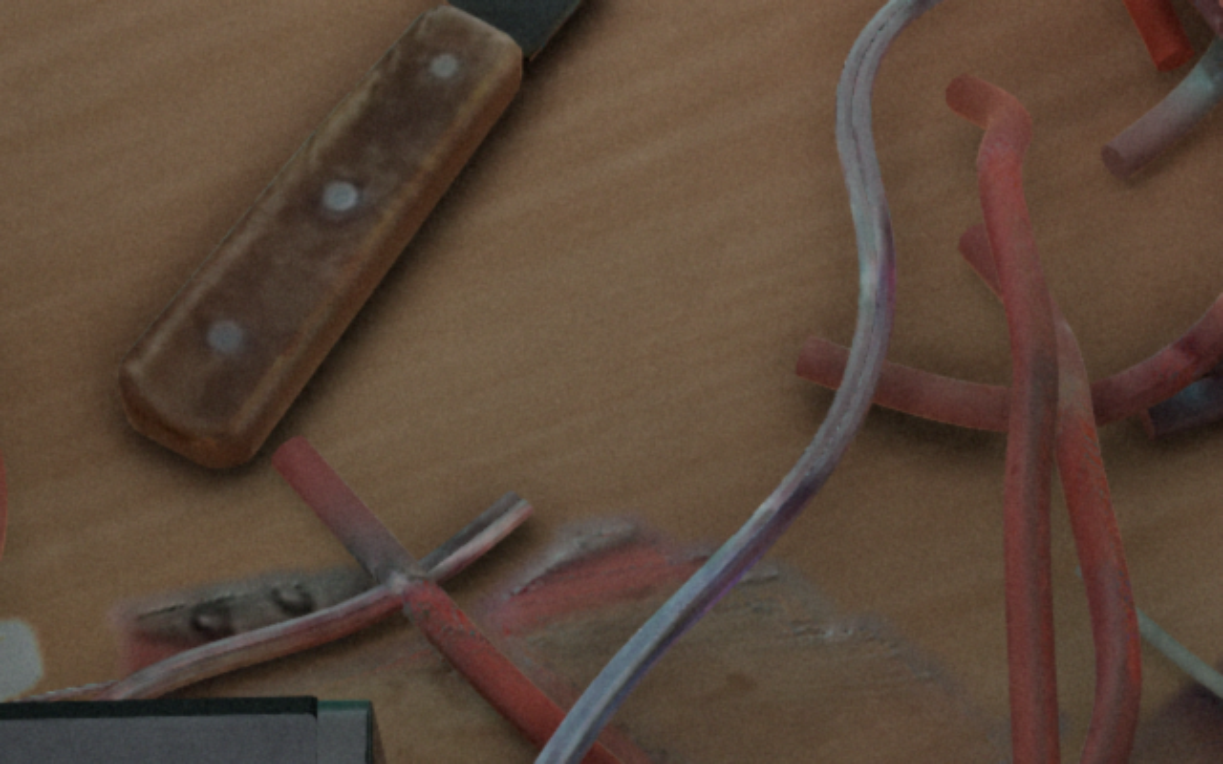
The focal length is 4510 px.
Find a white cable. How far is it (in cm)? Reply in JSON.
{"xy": [857, 165], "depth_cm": 73.4}
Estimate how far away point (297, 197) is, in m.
0.767
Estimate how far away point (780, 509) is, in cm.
70.4
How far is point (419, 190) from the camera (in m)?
0.769
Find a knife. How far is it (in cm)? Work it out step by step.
Position in the image: (251, 367)
Endpoints: (287, 162), (404, 248)
Span in pixels = sqrt((404 - 287)**2 + (248 - 162)**2) = 145 px
True span ~ 2.5 cm
Distance from the camera = focal length * true span / span in pixels = 4510 * 2.5 / 145 = 77.8 cm
